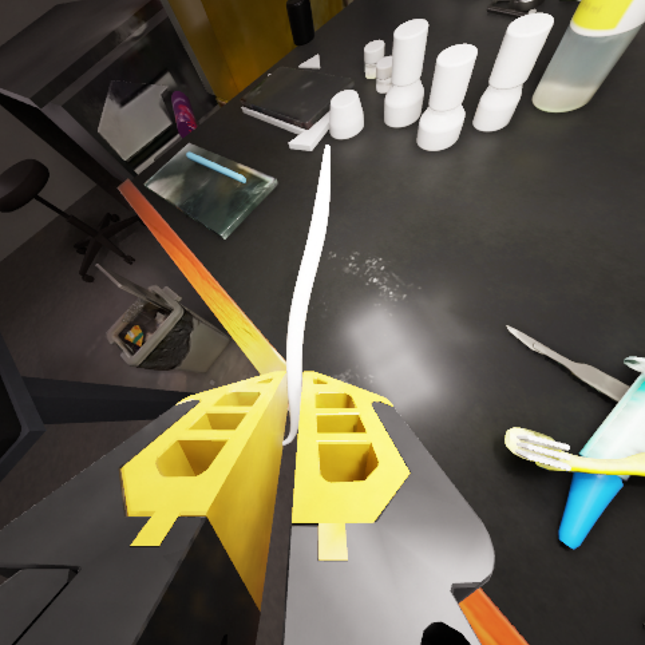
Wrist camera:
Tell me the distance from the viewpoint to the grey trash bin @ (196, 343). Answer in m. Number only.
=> 0.934
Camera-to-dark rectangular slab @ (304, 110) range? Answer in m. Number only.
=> 0.283
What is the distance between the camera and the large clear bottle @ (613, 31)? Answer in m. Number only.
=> 0.174
